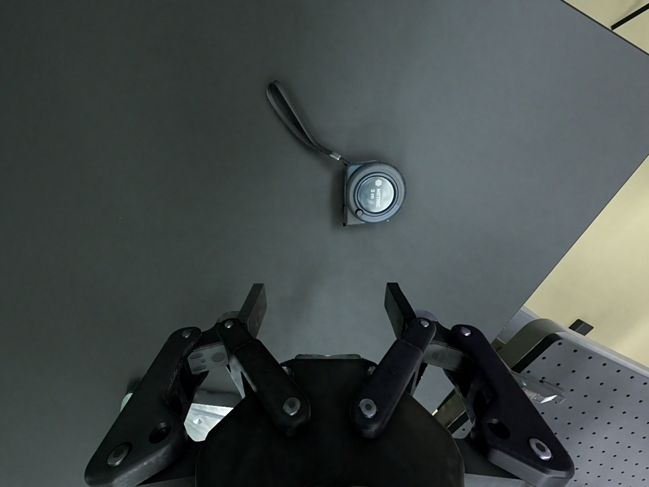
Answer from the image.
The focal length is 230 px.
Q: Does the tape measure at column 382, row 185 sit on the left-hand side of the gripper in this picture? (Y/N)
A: N
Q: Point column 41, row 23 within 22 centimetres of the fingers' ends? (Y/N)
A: N
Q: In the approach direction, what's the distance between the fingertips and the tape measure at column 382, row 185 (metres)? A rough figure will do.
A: about 0.07 metres
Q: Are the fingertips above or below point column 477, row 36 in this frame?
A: below
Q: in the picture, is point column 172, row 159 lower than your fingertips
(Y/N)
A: N
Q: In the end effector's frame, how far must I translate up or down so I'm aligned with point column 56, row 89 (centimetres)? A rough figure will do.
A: 15 centimetres up
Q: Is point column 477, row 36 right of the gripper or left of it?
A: right
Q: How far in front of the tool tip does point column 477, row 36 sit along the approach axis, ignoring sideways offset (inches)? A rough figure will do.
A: about 4 inches
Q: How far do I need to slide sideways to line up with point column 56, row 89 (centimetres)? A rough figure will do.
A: 25 centimetres to the left
